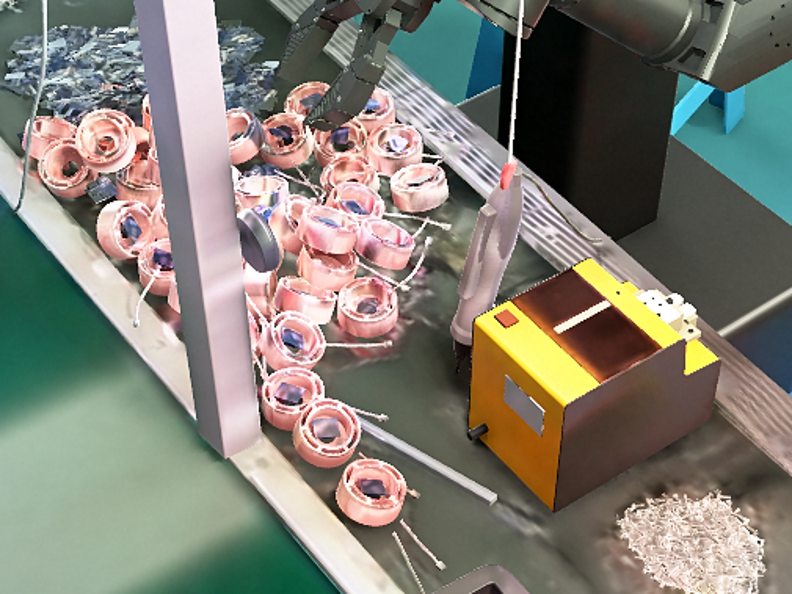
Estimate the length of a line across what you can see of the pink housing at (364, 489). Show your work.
Actual size ≈ 5.5 cm
Opposite edges: (340, 481), (402, 502)
Apparent size = √((402 − 340)² + (502 − 481)²) = 65 px
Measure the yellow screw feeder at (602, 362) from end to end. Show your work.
Actual size ≈ 22.2 cm
Opposite edges: (473, 440), (693, 308)
Apparent size = √((693 − 473)² + (440 − 308)²) = 257 px
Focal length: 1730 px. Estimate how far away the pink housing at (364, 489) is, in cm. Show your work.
Depth = focal length × actual size ÷ apparent size = 1730 × 5.5 ÷ 65 = 146.4 cm
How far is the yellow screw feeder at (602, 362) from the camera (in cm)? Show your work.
Depth = focal length × actual size ÷ apparent size = 1730 × 22.2 ÷ 257 = 149.4 cm
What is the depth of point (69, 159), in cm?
174.2
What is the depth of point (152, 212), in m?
1.681
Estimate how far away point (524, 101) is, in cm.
215.4
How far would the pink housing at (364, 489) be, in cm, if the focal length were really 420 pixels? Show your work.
Depth = focal length × actual size ÷ apparent size = 420 × 5.5 ÷ 65 = 35.5 cm
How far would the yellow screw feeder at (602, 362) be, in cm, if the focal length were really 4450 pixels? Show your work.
Depth = focal length × actual size ÷ apparent size = 4450 × 22.2 ÷ 257 = 384.4 cm
